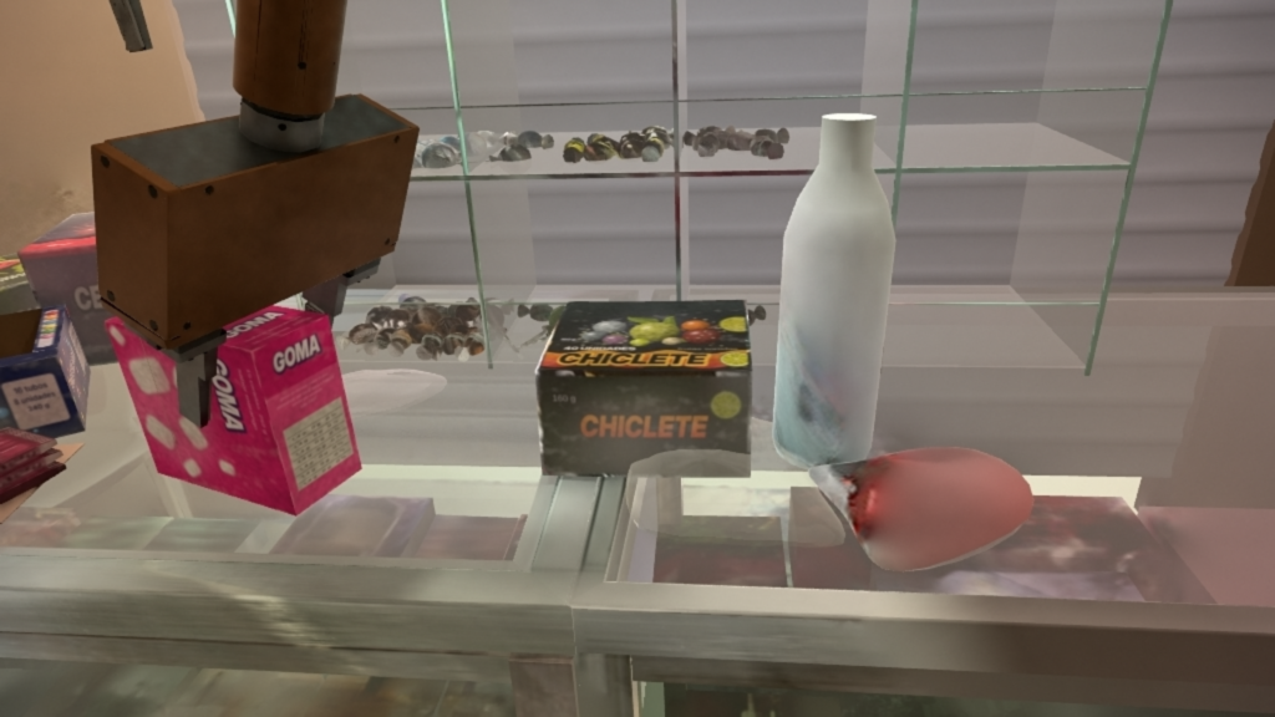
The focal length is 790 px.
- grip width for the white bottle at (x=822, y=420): 59mm
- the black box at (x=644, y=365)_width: 125mm
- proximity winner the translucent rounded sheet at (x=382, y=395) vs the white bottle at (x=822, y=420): the white bottle
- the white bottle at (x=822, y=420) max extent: 198mm
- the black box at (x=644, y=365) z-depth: 460mm
